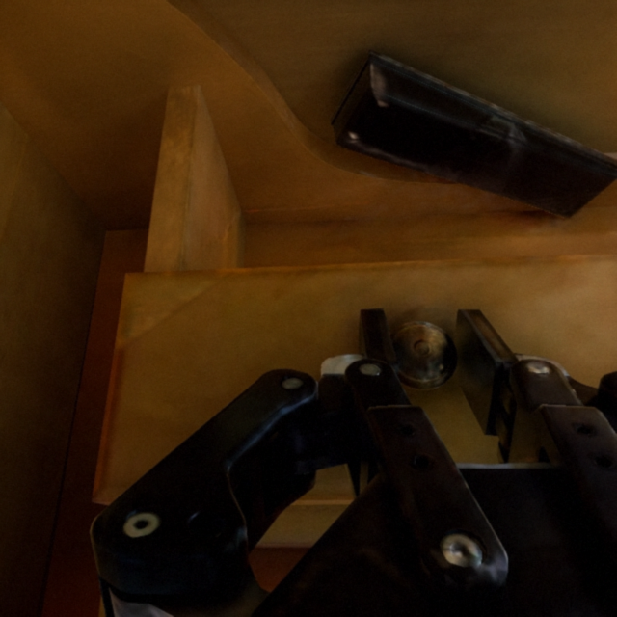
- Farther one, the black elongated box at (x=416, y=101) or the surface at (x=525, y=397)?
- the black elongated box at (x=416, y=101)
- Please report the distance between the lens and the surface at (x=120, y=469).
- 17.4 cm
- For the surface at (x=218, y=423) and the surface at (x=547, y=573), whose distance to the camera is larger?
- the surface at (x=218, y=423)
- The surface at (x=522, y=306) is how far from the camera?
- 18.5 cm
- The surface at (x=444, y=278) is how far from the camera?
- 19.2 cm
